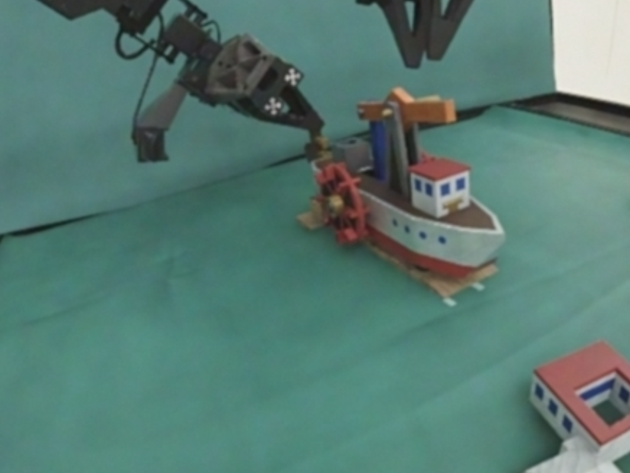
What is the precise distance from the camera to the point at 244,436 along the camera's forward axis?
23.8 cm

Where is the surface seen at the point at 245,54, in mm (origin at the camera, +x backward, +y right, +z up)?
(-407, -65, 162)

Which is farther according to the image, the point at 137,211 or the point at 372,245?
the point at 137,211

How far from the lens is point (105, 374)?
0.298 metres

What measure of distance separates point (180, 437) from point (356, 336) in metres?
0.126

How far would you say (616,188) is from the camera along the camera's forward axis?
17.11 inches

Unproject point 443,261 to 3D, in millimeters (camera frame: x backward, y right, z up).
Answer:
(-319, 87, -18)

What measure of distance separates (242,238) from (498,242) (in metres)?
0.254

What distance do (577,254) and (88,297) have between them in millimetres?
415

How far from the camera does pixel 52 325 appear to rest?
362mm

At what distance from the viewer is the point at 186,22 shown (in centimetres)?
39.1

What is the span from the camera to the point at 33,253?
1.669 feet

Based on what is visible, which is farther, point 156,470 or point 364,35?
point 364,35

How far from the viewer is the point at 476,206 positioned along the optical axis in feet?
1.064

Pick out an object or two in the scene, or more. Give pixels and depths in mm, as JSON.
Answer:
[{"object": "beam", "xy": [444, 110], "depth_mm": 286}, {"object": "wheelhouse", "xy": [454, 183], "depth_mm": 315}, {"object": "wheel", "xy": [349, 199], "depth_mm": 376}]

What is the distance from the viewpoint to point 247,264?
41.2cm

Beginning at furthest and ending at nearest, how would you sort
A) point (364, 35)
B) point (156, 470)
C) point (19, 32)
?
point (364, 35) > point (19, 32) > point (156, 470)

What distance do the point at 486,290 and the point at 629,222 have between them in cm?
17.4
